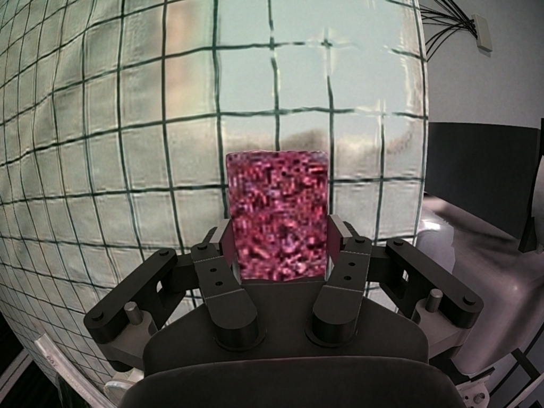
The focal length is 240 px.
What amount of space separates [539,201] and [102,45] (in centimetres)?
46.6

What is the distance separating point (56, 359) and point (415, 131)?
549mm

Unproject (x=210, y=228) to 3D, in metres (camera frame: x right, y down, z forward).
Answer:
(-0.045, 0.018, 0.169)

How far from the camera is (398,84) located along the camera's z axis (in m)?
0.139

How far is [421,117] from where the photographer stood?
14.6 centimetres

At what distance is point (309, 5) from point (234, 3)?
2.04 inches

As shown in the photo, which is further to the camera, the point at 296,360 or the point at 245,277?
the point at 245,277

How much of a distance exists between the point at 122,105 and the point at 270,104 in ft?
0.355

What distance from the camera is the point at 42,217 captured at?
16.8 centimetres

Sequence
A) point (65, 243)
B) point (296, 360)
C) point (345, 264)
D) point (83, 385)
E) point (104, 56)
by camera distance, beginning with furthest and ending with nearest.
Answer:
point (83, 385), point (65, 243), point (104, 56), point (345, 264), point (296, 360)

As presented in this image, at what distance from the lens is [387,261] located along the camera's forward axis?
3.91 inches

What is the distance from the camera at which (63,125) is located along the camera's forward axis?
0.143 m

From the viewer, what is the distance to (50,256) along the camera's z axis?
0.591ft

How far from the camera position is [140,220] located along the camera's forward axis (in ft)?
0.549

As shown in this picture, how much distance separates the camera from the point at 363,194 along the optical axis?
0.163 m

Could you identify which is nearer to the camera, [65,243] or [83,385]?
[65,243]

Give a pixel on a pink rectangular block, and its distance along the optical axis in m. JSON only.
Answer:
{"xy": [296, 247], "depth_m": 0.152}

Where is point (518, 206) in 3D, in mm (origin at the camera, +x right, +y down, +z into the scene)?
(311, 3, 185)
